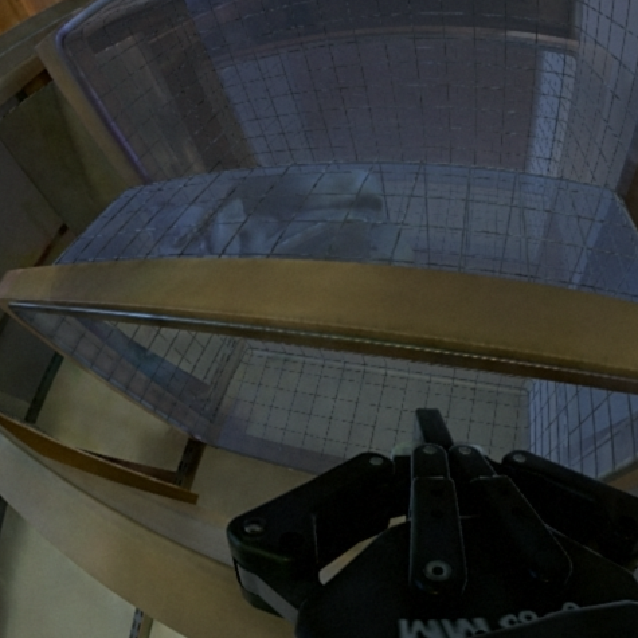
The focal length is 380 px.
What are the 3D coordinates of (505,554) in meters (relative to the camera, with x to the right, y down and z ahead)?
(0.042, 0.053, 0.067)

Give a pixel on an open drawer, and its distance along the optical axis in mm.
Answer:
[492, 305], 133 mm

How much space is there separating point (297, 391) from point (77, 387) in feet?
2.122

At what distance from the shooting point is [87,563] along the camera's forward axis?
115mm

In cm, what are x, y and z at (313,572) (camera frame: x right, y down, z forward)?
(-0.3, 5.9, 7.5)

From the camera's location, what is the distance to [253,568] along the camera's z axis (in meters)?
0.076

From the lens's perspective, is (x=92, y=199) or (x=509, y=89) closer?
(x=509, y=89)

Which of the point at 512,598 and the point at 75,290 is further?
the point at 75,290

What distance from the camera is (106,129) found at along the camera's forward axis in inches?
14.40

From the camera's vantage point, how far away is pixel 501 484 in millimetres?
87

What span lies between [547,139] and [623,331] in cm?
40.5

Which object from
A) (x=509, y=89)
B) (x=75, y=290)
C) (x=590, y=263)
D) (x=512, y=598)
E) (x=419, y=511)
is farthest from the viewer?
(x=509, y=89)

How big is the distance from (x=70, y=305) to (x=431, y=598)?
26.4 cm

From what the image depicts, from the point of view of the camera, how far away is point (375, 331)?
5.52 inches

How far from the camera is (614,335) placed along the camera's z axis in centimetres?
11.2

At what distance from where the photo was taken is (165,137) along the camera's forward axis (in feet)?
1.423

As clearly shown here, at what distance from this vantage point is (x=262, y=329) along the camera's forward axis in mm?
161

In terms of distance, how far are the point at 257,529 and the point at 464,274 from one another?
0.120m
